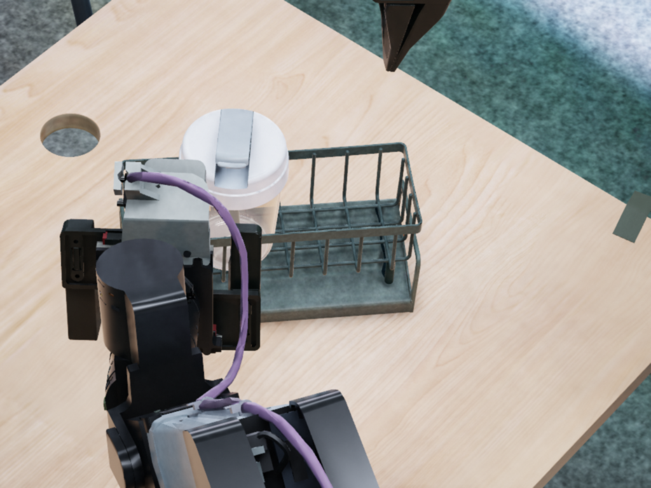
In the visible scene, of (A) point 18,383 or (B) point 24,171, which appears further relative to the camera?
(B) point 24,171

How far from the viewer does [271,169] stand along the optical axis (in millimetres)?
1951

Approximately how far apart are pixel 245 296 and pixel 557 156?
53.05 inches

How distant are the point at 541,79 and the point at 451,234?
1015mm

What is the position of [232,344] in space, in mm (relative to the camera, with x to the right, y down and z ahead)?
(-66, 71, 1829)

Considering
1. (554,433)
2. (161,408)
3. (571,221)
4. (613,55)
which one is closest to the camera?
(161,408)

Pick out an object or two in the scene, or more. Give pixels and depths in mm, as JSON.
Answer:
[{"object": "dark green wire basket", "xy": [318, 255], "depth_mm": 2074}]

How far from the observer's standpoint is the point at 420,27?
1883 mm

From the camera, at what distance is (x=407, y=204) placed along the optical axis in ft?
6.67

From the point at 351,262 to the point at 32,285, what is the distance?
0.26m

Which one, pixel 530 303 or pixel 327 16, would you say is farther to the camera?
pixel 327 16

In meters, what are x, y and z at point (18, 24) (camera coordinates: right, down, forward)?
(-0.373, -0.267, 3.134)

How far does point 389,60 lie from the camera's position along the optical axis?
75.14 inches

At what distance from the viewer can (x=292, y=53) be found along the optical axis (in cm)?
226.5

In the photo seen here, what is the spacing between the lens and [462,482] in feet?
6.45

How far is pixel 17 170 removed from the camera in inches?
84.87

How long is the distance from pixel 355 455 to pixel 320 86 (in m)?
0.84

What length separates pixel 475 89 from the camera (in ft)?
10.17
